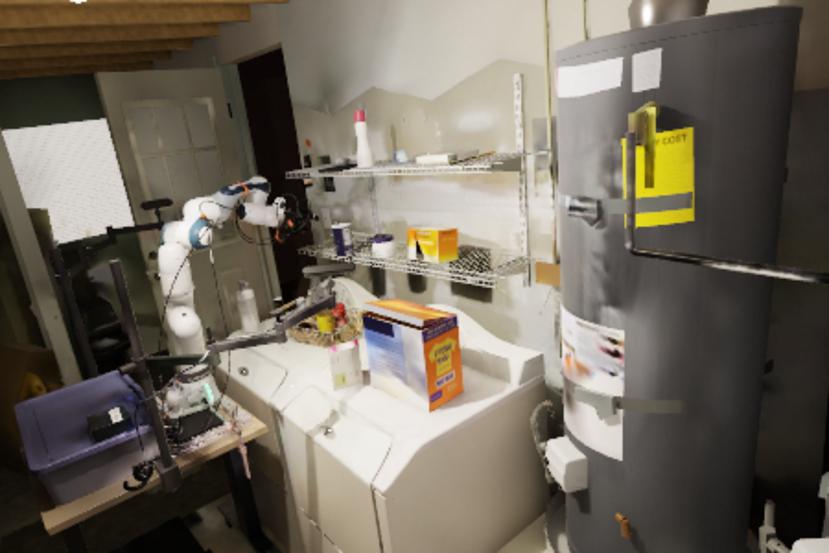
Prompt: how wide would u say the detergent box located at x=417, y=352 is
Response: 31 centimeters.

Prompt: Which one is farther, camera-wise: the detergent box located at x=417, y=352 or the orange box located at x=444, y=244?
Response: The orange box.

